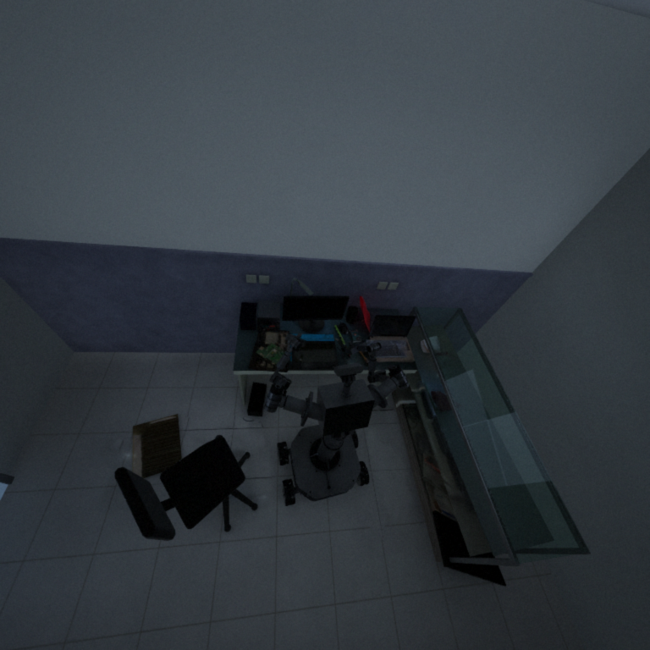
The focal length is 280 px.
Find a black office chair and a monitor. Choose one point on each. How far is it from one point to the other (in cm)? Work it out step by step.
Black office chair: pixel (194, 498), depth ≈ 190.3 cm
Monitor: pixel (326, 308), depth ≈ 227.8 cm
Gap in the image plane ≈ 157.0 cm
Depth gap = 227.8 − 190.3 = 37.5 cm
Total distance = √(gap in the image plane² + depth gap²) = √(157.0² + 37.5²) = 161.4 cm
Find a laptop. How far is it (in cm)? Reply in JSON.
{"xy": [397, 332], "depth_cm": 245.4}
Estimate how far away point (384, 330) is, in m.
2.42
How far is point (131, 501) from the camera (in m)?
1.42
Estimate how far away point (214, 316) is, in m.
2.59
